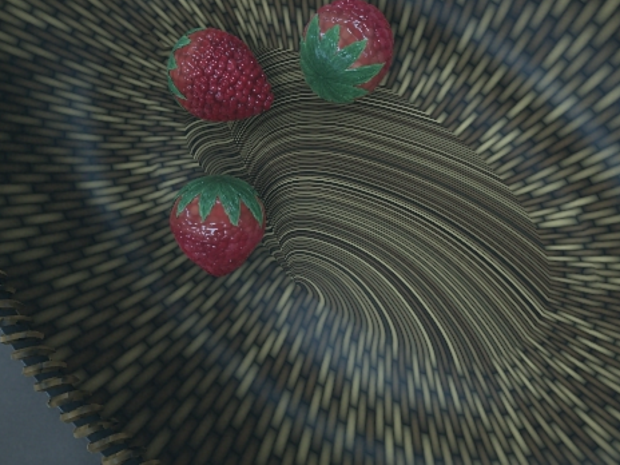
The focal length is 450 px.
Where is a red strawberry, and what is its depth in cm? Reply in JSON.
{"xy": [213, 242], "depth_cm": 13.9}
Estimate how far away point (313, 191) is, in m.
0.167
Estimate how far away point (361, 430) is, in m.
0.154
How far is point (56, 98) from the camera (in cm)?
17.0
